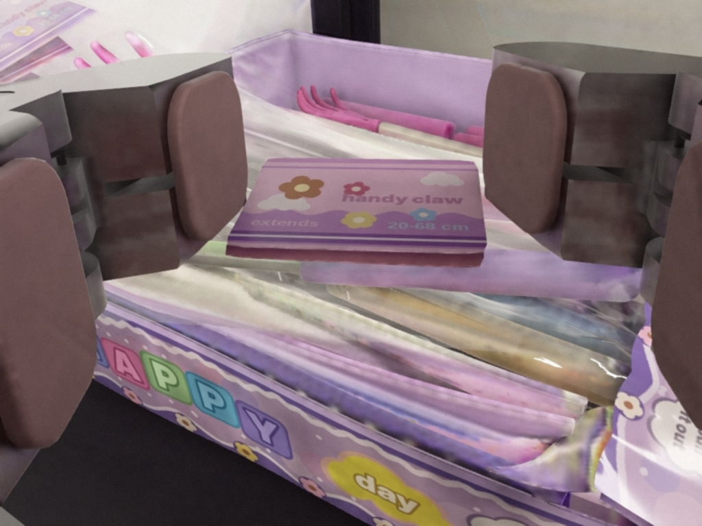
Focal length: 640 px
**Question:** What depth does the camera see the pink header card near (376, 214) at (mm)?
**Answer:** Roughly 142 mm from the viewpoint.

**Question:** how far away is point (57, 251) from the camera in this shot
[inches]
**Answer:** It's roughly 2.9 in from the lens.

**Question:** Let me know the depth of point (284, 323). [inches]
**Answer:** It's roughly 6.9 in from the lens.

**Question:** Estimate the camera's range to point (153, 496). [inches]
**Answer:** Looks like 8.3 in.

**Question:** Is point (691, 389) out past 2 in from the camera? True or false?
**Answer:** true

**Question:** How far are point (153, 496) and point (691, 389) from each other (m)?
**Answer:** Approximately 0.185 m.

